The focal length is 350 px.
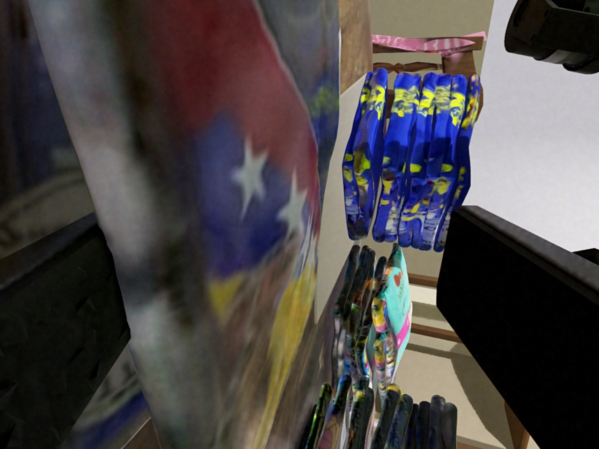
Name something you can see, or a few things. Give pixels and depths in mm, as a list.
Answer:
- folded blue fabric (437, 153): 431 mm
- dark pack (450, 443): 419 mm
- multicoloured pack (379, 345): 490 mm

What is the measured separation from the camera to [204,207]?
66 millimetres

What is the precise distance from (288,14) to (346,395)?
1.638 ft

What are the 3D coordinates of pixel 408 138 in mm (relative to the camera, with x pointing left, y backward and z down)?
(-144, -461, -114)

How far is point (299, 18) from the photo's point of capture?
4.36 inches

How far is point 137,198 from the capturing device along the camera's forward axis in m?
0.05

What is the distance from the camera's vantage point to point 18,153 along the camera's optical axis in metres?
0.08

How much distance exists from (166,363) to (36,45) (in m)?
0.07

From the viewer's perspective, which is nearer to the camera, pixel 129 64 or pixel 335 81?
pixel 129 64

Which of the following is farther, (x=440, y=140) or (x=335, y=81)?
(x=440, y=140)

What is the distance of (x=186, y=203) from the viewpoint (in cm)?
6.1

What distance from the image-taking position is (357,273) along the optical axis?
582 millimetres

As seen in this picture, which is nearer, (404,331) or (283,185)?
(283,185)

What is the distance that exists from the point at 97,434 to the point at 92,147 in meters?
0.10

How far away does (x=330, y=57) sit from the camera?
16.9 cm

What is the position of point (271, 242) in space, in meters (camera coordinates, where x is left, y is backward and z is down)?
(0.008, -0.103, 0.005)

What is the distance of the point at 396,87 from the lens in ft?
1.69

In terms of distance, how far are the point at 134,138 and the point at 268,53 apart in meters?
0.04
